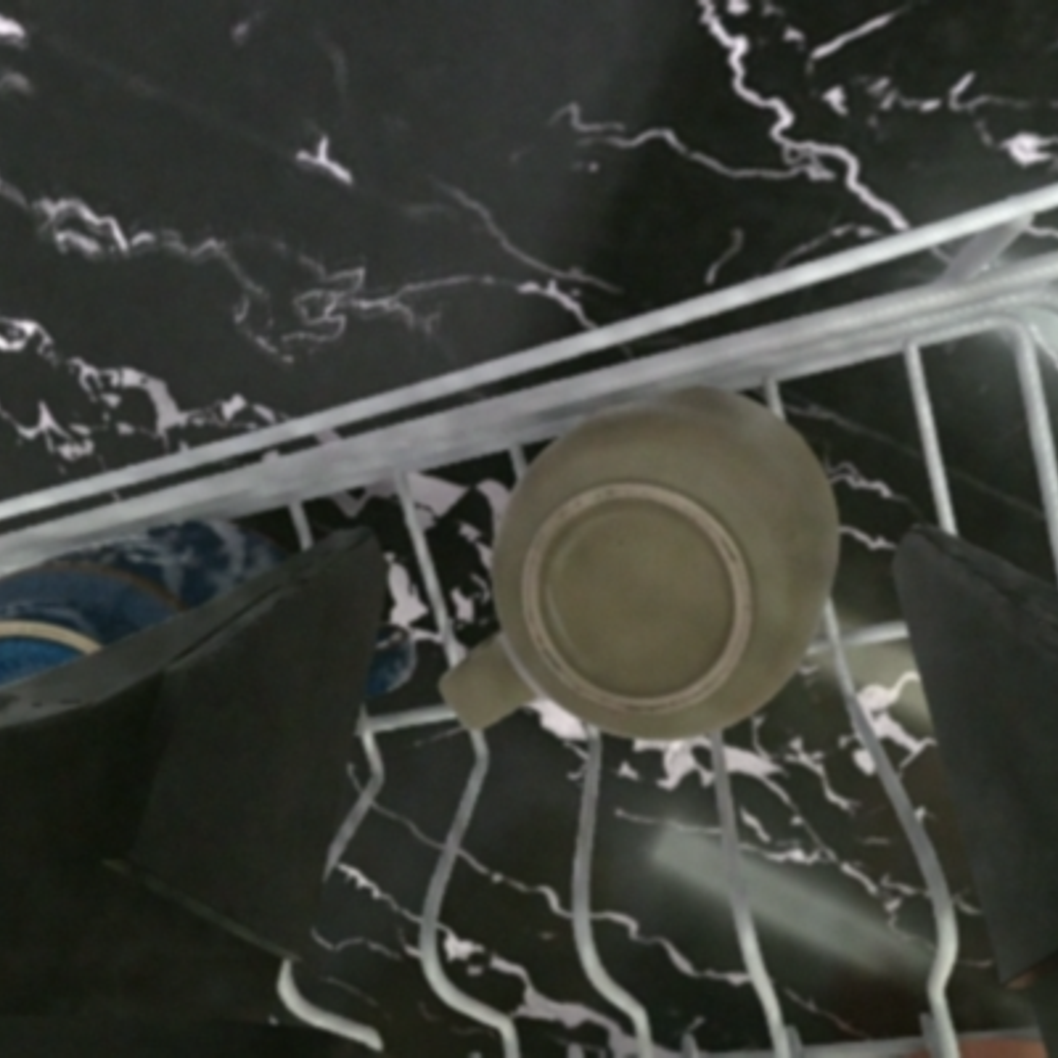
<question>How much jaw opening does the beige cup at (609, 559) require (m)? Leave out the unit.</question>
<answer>0.058</answer>
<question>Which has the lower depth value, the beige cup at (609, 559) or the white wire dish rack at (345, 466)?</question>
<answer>beige cup</answer>
